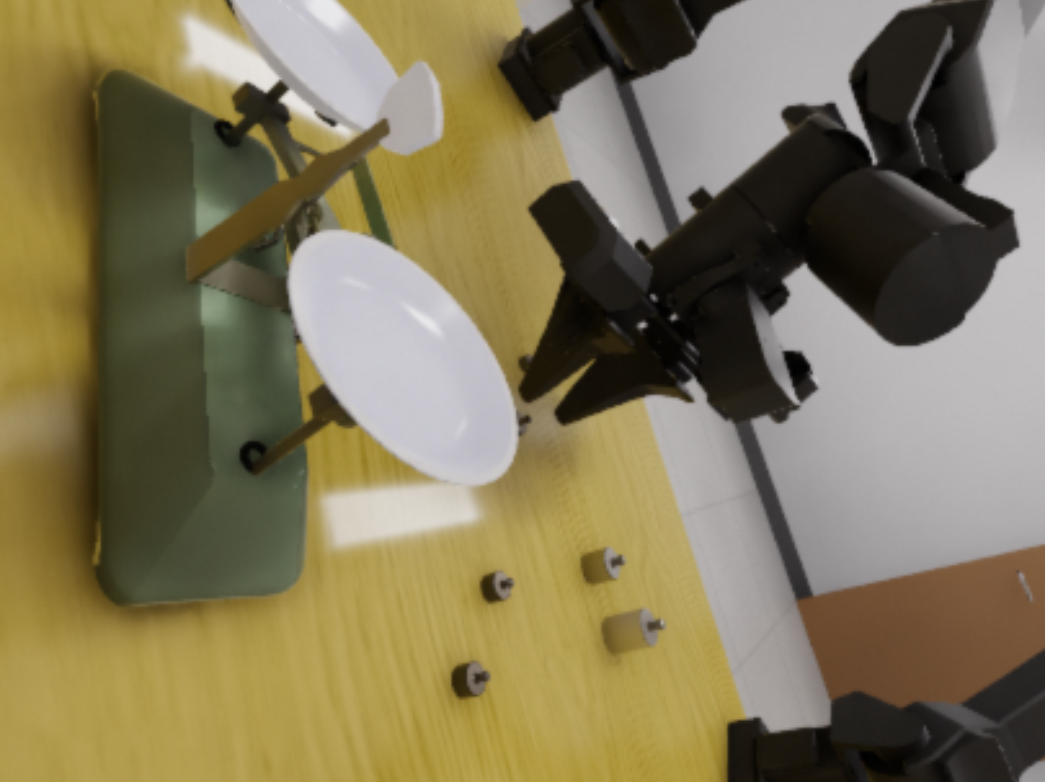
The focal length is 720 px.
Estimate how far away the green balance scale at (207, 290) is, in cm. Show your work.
Actual size ≈ 17.6 cm
Edges: (268, 93), (268, 598)
Size in pixels = 598 − 93 = 505 px
Distance from the camera = focal length × actual size ÷ size in pixels = 720 × 17.6 ÷ 505 = 25.1 cm
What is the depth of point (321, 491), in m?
0.292
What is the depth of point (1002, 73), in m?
0.349
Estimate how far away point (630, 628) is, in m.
0.434
